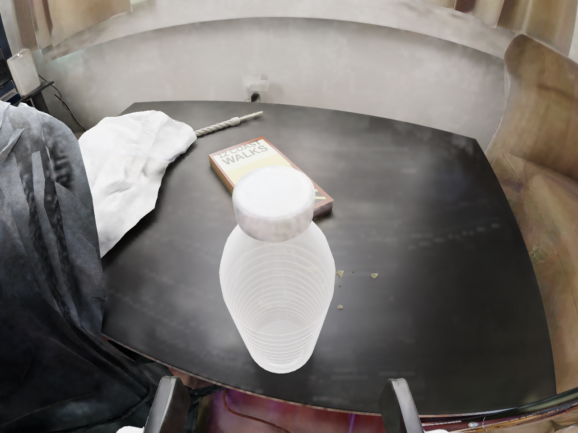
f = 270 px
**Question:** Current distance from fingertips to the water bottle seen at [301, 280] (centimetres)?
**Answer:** I estimate 4.3cm.

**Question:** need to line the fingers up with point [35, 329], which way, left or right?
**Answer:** Point [35, 329]? left.

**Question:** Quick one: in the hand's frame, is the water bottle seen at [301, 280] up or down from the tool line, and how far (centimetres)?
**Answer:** Shift 3.9cm up.

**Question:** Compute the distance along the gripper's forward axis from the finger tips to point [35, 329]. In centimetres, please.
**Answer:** Roughly 5.9cm.

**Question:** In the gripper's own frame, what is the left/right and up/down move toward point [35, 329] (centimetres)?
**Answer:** You'd move 28.8cm left and 9.4cm down.

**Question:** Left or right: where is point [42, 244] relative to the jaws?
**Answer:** Left, as far as I can tell.

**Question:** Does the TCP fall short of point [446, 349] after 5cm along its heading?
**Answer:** yes

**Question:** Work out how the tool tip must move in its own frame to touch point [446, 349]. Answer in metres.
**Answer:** It's 0.167m right, 0.114m down and 0.084m forward.

